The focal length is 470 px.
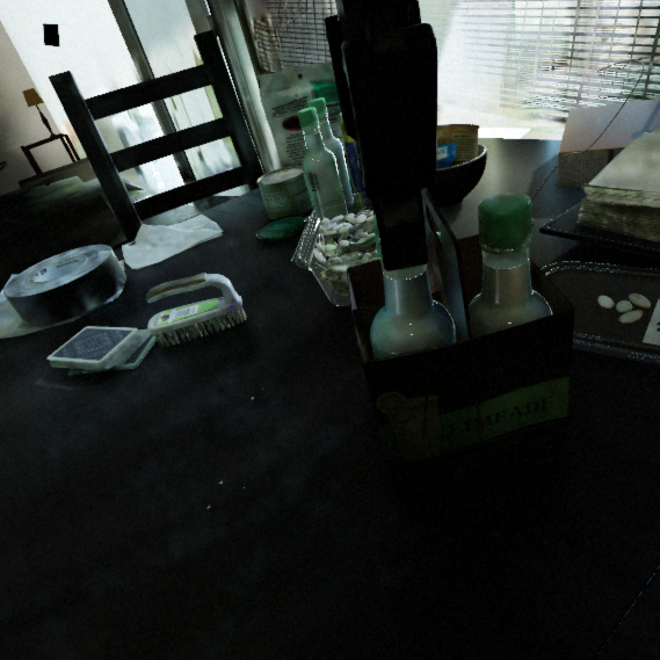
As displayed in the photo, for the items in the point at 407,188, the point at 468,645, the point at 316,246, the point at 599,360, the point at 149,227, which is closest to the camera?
the point at 407,188

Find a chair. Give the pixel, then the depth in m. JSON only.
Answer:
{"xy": [74, 100], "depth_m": 1.118}

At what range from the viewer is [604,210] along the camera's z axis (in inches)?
16.80

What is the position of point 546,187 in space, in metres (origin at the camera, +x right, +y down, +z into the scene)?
(0.301, -0.198, 0.644)

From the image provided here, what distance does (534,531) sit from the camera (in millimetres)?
263

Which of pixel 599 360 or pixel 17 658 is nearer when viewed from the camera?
pixel 17 658

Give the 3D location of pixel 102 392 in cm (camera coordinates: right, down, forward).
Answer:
(-23.3, 6.4, 48.1)

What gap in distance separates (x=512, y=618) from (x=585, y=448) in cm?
12.0

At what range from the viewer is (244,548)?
29.8cm

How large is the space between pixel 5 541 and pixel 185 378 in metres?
0.186

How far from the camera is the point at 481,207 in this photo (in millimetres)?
230

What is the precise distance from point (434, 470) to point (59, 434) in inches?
13.83

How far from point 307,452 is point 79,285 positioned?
456mm

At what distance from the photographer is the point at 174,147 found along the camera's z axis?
1229 millimetres

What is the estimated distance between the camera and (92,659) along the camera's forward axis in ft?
0.863

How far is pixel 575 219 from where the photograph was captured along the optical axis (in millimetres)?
469

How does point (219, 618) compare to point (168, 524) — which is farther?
point (168, 524)

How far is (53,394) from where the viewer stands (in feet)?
1.635
